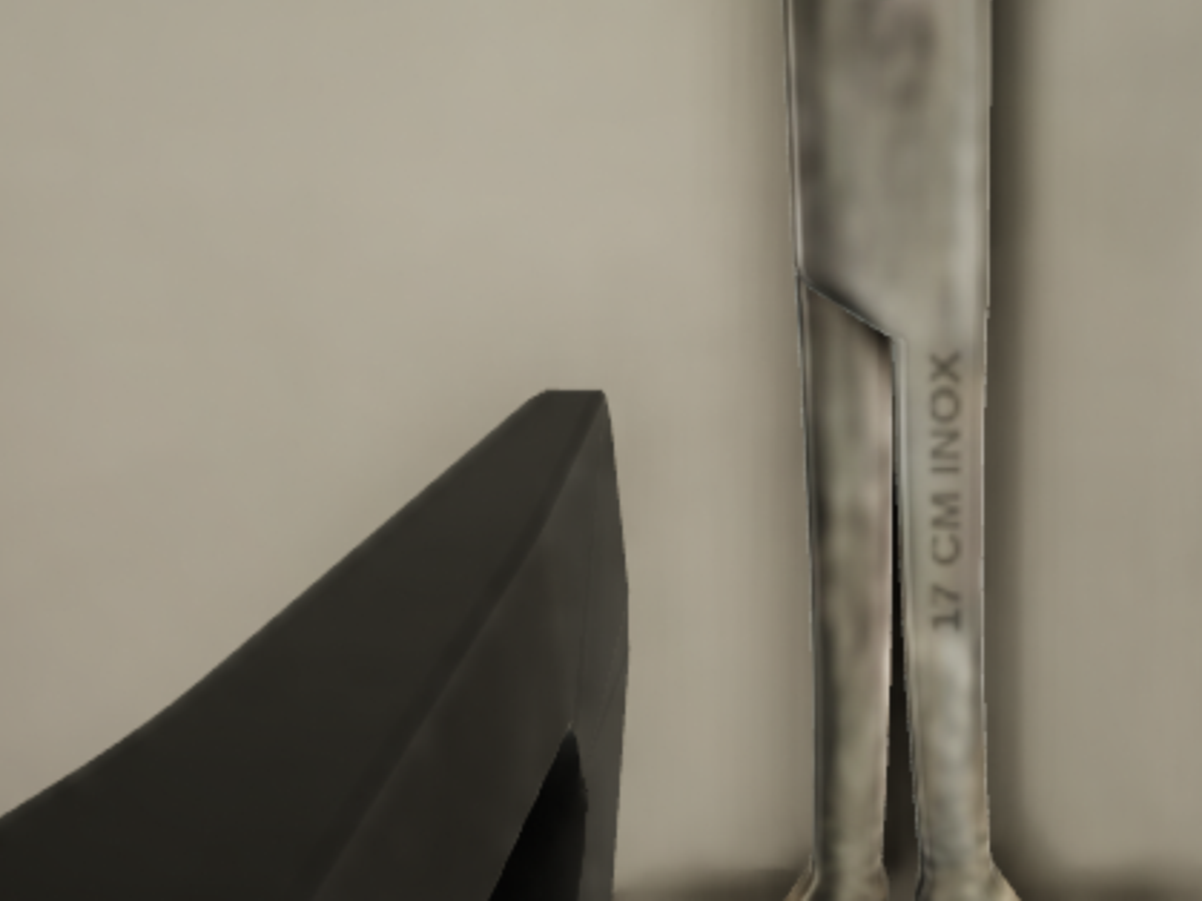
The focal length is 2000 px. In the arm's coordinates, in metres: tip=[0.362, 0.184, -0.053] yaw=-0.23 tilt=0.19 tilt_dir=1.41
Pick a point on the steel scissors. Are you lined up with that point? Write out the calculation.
Steel scissors: at (862, 185)
Spot straight below the gripper: (922, 252)
Error right in the image ~ -0.003 m
Error up in the image ~ 0.004 m
Image right, in the arm's axes = (cos(yaw), sin(yaw)) = (cos(-0.23), sin(-0.23)) = (0.974, -0.228)
Image up, in the arm's axes = (-sin(yaw), cos(yaw)) = (0.228, 0.974)
Move = error right * image right + error up * image up = -0.003 * (0.974, -0.228) + 0.004 * (0.228, 0.974) = (-0.002, 0.005) m
Goal = tip + move = (0.362, 0.184) + (-0.002, 0.005) = (0.360, 0.189) m
Distance to move = sqrt((-0.002)**2 + 0.005**2) = 0.005 m
Lined up (within 0.02 m)? 0.005 < 0.02, so yes
